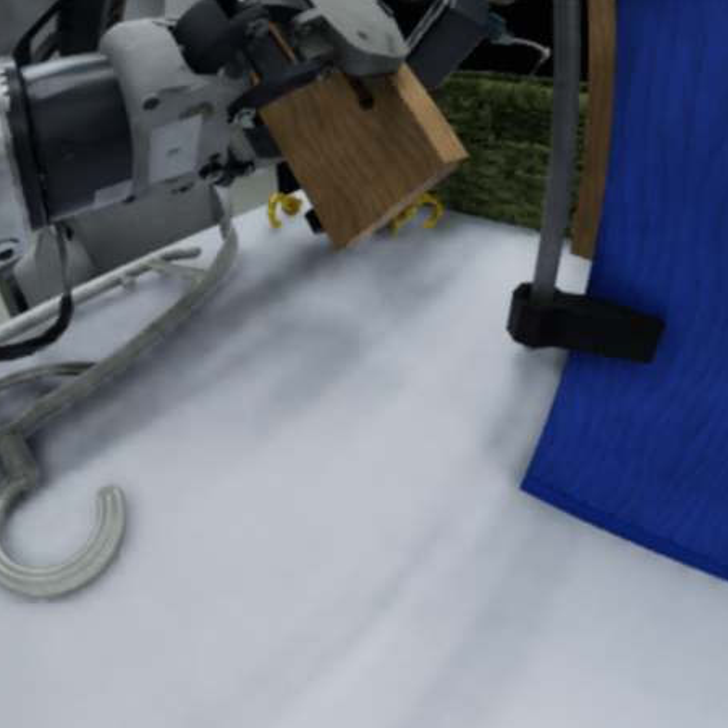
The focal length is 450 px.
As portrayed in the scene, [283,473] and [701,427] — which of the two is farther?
[283,473]

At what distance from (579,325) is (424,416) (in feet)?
0.33

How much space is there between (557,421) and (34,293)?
704 mm

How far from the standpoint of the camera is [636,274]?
9.8 cm

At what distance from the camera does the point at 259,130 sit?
0.690 ft

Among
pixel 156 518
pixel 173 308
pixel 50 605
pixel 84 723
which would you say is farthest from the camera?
pixel 173 308

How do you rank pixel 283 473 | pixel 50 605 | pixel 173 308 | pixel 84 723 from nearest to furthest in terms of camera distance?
pixel 84 723, pixel 50 605, pixel 283 473, pixel 173 308

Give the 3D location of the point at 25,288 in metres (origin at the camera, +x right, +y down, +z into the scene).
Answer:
(-0.549, -0.102, 0.581)

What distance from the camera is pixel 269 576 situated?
0.14 m

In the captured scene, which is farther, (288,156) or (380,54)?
(288,156)

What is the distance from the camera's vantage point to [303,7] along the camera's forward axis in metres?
0.12

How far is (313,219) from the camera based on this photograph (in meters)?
0.22

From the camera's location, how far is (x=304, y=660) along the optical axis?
0.11 metres

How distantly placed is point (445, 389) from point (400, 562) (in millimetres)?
90

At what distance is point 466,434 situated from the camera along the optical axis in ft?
0.61

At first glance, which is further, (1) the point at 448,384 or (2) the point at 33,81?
(1) the point at 448,384

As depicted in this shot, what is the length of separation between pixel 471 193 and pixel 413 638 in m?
0.35

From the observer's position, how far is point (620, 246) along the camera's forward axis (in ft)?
0.32

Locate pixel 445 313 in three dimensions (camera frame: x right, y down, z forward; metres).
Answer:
(0.048, -0.029, 0.261)

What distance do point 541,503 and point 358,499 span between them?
0.07 metres

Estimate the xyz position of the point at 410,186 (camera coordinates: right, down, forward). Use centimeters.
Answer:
(2.0, -6.9, 16.9)

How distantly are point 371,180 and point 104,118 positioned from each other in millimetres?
113

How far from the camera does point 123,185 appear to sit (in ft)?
0.41
